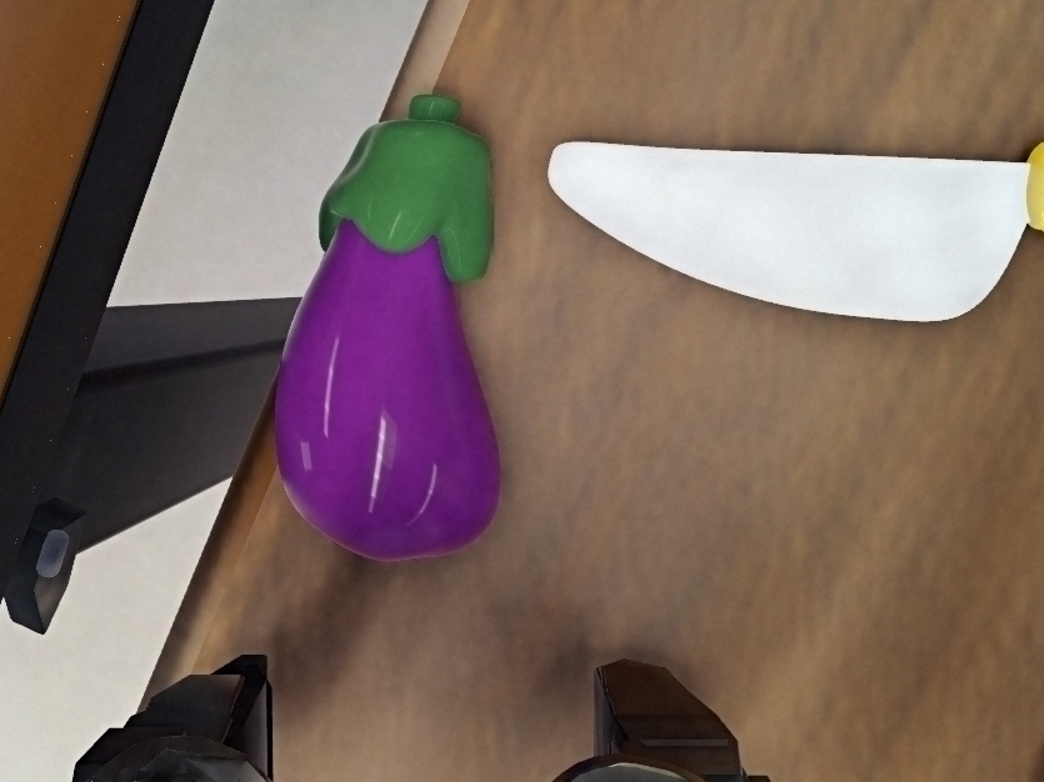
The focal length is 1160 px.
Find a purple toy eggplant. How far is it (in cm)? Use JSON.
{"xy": [374, 327], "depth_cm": 18.1}
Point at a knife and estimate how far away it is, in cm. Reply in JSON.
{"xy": [939, 246], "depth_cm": 18.1}
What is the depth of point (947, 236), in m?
0.181
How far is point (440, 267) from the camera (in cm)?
18.8
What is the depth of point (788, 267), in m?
0.186
